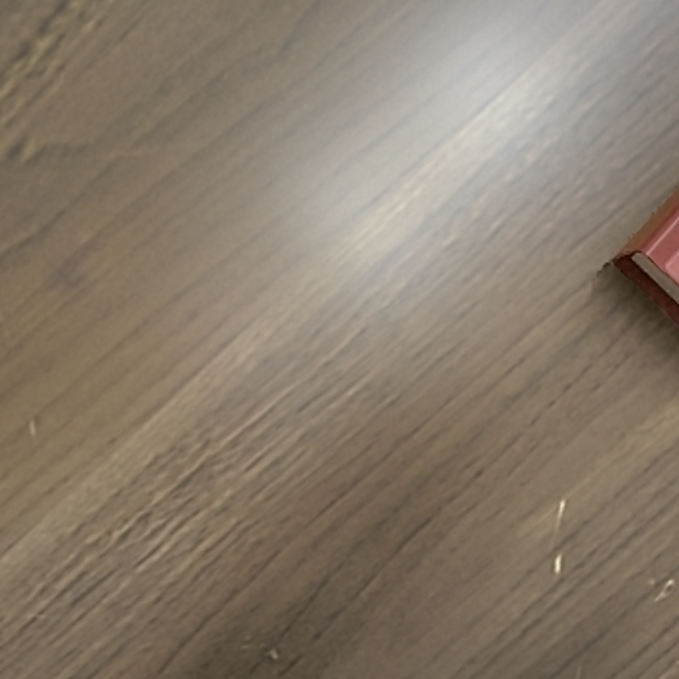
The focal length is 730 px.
The point at (x=561, y=178) — depth? (in millimetres) Answer: 207mm.
I need the actual distance from the point at (x=561, y=178) to the point at (x=300, y=417), not the on-screen one. (in millimetres) Answer: 101mm.
Along the viewing direction, how far away is the point at (x=300, y=417)? (in millimetres) Answer: 216mm.
How far off is the point at (x=530, y=296) from whoever took this picture? (in millimetres) Answer: 209mm.
Give the depth of the point at (x=483, y=362) relative to the camera. (in millimetres) Answer: 211mm.
